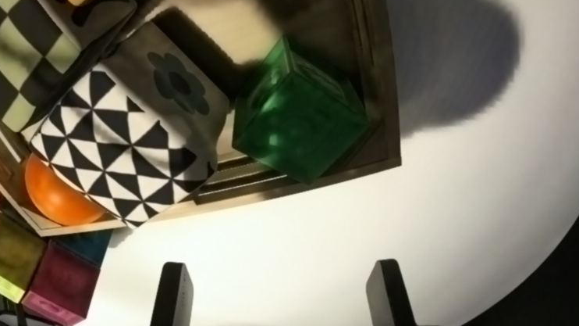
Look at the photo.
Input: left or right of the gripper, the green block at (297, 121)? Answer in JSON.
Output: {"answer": "right"}
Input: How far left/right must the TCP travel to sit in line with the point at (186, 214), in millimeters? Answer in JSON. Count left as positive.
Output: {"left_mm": 58}
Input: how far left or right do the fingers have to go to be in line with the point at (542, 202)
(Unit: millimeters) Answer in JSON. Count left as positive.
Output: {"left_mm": -374}
